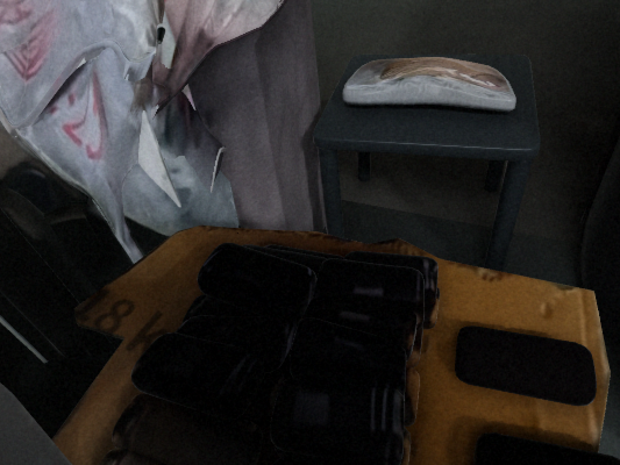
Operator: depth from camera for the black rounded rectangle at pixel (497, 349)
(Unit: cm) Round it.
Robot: Estimated at 29 centimeters.
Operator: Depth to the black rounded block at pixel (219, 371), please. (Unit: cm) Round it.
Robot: I'd say 26 centimeters.
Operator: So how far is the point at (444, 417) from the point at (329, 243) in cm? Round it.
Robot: It's about 17 centimeters.
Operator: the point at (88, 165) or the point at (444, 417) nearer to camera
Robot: Should be the point at (444, 417).
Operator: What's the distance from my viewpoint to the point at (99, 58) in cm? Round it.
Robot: It's roughly 42 centimeters from the lens.
